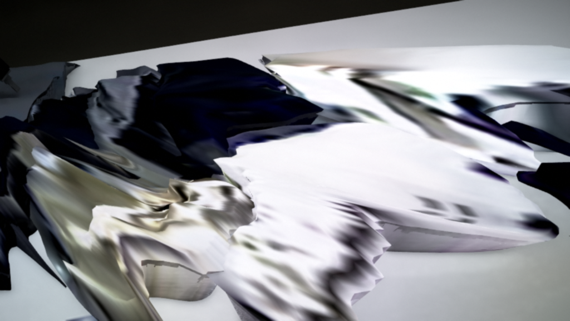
How far is the white garment near (304,189) from me, looking through this camera? Measure in feet. Tell me briefly.

Maybe 6.5 feet.

Please report the distance between the lens and the dark navy garment near (218,93). Measure in feet. Tell me briefly.

Somewhere near 7.4 feet.

Quick one: the cream garment near (145,224) nearer the lens than the spot at pixel (406,115)?

Yep

How far is the dark navy garment near (218,93) to the white garment near (304,189)? Measure in feet. Tell me briefly.

Just about 1.5 feet.

depth from camera for the spot at pixel (124,207)
Measure in feet. Tell me briefly.

6.4 feet from the camera.

What distance separates the spot at pixel (231,293) from the camera? Measure in feet. Tell me briefly.

5.8 feet from the camera.

